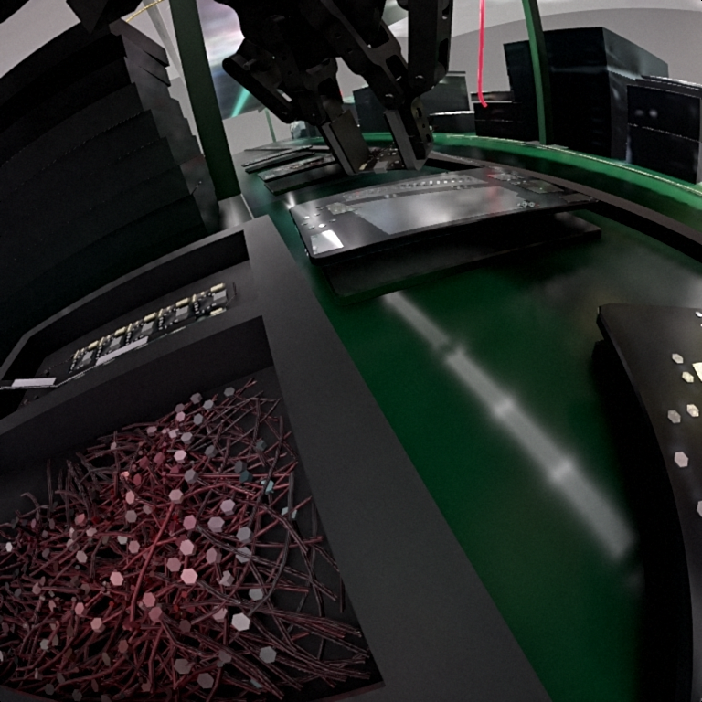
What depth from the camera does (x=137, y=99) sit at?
174 millimetres

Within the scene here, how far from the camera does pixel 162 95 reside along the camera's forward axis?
0.24 metres

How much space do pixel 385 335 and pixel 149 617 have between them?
0.15 m

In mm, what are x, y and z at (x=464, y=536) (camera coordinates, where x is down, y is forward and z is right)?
(56, 90, 35)

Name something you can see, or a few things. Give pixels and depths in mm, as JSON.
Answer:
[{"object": "flat rectangular panel", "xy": [347, 243], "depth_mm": 196}]

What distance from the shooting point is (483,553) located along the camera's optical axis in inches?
3.30

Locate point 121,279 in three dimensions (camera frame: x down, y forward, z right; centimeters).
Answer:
(-4.9, 19.3, -15.7)

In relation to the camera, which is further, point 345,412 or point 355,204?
point 355,204

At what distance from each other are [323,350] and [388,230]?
0.14 metres

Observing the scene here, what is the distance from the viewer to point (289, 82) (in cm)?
13.4

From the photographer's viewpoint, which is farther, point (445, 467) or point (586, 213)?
point (586, 213)

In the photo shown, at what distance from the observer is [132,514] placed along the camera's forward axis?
76mm

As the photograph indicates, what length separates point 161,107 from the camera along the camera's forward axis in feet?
0.77

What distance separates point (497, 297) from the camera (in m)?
0.18

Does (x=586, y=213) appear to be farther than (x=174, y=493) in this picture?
Yes

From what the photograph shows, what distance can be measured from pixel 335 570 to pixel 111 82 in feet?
1.07

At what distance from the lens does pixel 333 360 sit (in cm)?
8.3

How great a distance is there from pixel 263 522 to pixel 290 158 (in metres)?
1.14
